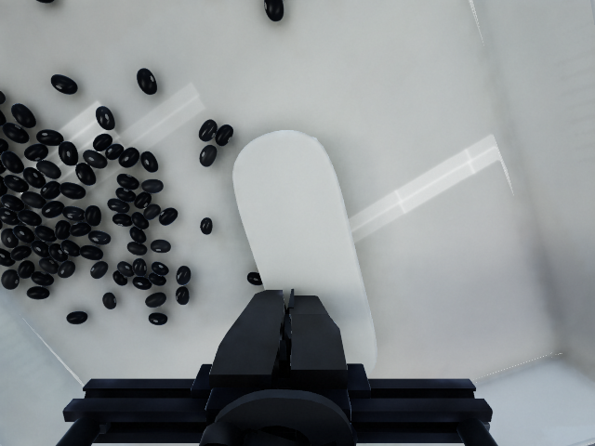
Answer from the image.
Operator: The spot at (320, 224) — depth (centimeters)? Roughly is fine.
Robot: 10
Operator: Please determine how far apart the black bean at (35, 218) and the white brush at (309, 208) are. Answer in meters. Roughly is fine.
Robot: 0.12
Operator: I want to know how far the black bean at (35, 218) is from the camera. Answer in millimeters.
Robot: 125
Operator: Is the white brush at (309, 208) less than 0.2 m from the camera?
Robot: yes
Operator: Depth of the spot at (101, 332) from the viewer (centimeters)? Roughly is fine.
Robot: 14
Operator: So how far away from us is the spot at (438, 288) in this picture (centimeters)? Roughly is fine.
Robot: 14
